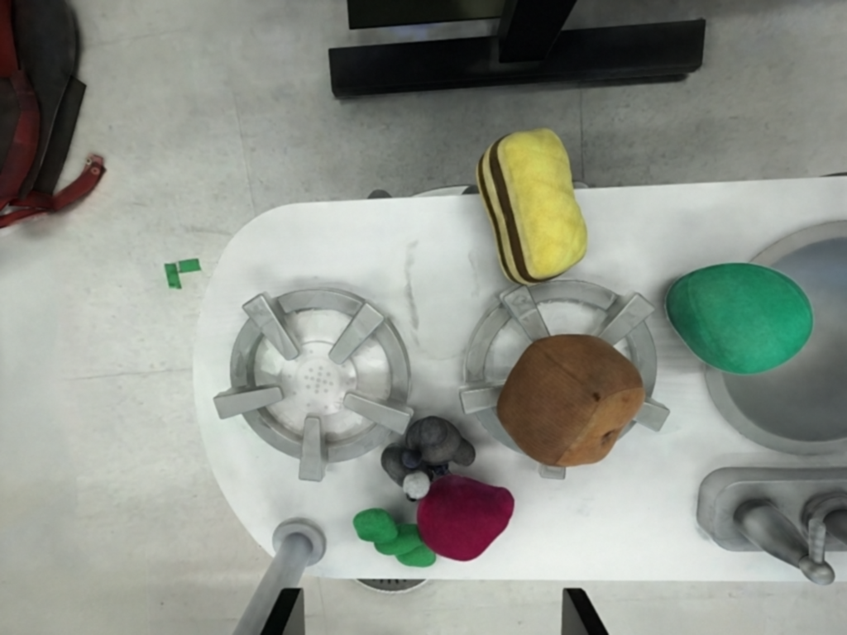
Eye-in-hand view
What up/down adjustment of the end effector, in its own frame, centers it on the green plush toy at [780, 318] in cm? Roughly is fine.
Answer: up 9
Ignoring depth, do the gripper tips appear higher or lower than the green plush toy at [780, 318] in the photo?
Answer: lower
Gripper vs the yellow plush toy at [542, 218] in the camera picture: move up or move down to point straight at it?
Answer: up
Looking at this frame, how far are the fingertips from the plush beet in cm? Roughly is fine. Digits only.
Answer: 11
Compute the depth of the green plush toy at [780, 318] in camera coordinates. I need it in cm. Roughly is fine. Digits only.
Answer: 20
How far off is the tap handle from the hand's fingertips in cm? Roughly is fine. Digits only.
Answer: 25
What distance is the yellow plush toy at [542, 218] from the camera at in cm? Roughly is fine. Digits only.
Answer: 20
